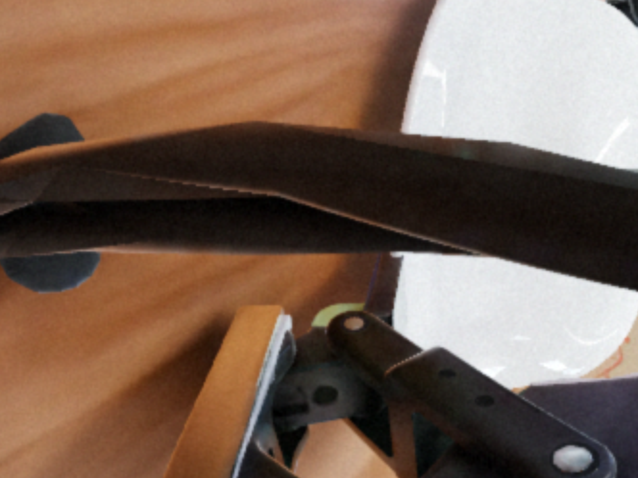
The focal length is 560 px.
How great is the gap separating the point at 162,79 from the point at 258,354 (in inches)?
2.06

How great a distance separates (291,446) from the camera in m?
0.12

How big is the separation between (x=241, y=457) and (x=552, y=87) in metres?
0.13

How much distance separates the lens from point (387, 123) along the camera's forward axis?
0.16 m

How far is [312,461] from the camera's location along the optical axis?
162 mm

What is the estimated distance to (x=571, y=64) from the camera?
0.478 feet

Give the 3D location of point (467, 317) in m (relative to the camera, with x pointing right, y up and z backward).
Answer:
(0.044, -0.024, -0.162)

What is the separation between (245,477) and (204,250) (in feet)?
0.17

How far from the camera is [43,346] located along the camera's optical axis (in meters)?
0.09

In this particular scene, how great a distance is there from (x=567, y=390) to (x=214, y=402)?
6.0 cm

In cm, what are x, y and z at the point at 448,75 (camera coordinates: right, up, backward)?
(3.6, 4.6, -14.8)

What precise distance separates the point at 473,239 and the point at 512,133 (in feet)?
0.44

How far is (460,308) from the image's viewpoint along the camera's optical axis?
0.525 feet

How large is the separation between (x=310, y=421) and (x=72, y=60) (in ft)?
0.28

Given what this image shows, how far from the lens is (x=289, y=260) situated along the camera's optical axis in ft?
0.45

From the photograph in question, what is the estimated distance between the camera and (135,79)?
3.66 inches

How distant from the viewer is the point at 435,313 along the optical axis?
16.2 centimetres

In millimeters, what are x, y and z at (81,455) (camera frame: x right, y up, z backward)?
(-47, -42, -97)
